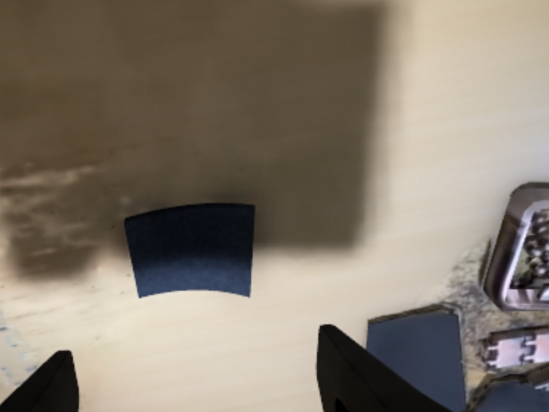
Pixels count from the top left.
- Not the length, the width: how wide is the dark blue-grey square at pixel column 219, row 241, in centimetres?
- 3.5 centimetres
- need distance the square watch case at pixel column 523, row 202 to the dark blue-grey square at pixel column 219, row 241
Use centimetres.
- 8.7 centimetres
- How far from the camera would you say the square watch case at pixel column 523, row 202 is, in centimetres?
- 14.8 centimetres
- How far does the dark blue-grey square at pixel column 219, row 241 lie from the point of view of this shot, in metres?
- 0.148 metres
